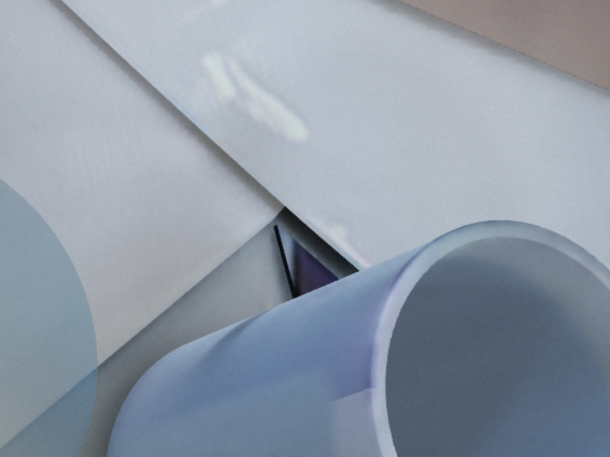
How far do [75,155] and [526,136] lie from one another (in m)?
0.18

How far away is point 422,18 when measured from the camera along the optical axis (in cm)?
83.7

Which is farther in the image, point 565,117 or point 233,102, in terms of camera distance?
point 565,117

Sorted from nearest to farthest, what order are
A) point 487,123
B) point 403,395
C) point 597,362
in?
point 597,362
point 403,395
point 487,123

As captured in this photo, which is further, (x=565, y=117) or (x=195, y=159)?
(x=565, y=117)

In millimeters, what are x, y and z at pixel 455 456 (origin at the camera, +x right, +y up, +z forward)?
(46, -70, 738)

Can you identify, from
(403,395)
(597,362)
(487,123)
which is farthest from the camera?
(487,123)

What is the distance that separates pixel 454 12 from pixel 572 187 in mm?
75

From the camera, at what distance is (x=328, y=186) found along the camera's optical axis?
2.588ft

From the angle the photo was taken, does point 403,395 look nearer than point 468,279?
No

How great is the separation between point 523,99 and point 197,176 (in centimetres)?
14.0

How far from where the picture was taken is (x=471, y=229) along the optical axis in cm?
64.0

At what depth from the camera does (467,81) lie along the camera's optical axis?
0.84 m

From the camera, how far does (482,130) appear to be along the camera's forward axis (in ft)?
2.74

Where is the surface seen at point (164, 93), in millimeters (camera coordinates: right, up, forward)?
(-45, 43, 764)

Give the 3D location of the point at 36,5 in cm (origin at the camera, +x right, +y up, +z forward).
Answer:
(-8.4, 6.9, 75.3)

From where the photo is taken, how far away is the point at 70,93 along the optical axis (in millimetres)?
752

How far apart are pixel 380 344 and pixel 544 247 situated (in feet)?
0.22

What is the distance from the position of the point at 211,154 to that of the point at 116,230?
1.81 inches

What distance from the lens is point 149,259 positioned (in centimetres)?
75.3

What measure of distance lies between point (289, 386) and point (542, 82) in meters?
0.25

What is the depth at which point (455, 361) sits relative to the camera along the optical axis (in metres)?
0.72

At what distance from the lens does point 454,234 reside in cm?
63.6
